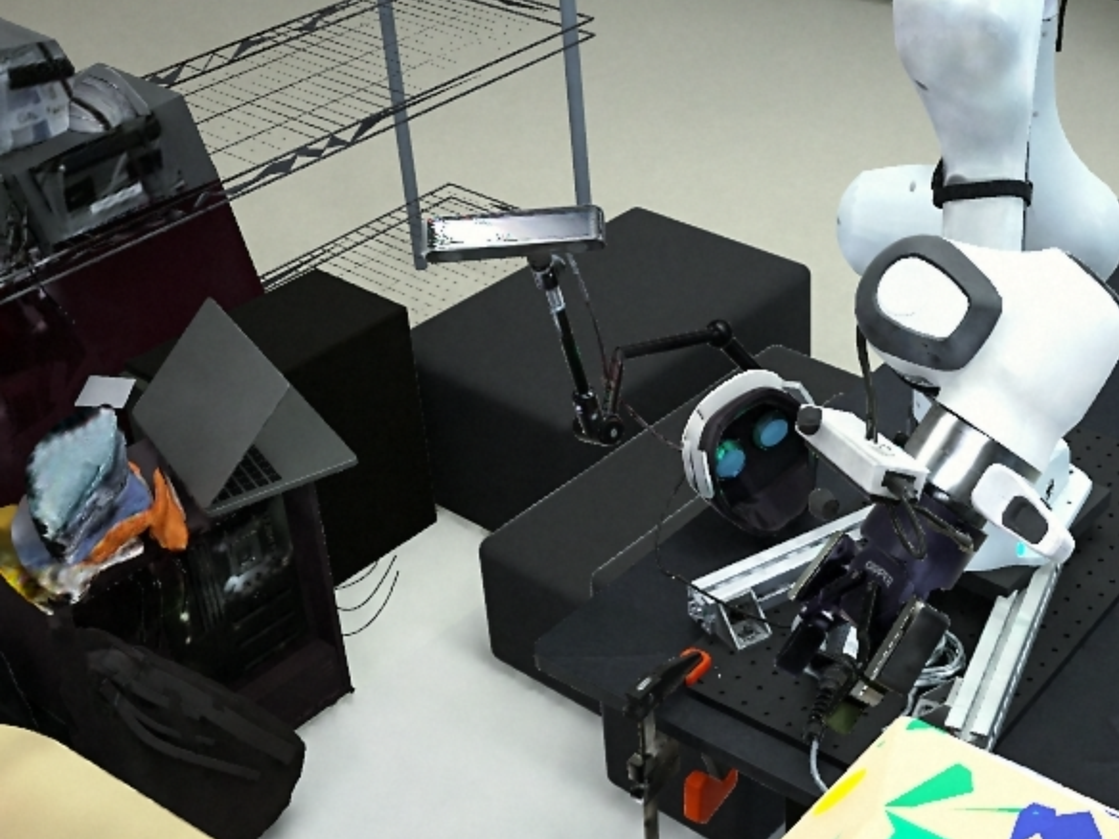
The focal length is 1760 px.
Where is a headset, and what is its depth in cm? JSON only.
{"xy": [748, 487], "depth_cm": 184.9}
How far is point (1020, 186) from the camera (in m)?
1.297
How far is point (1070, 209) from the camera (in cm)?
151.2
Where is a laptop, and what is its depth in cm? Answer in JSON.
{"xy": [223, 376], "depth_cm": 245.2}
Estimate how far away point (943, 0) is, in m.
1.225
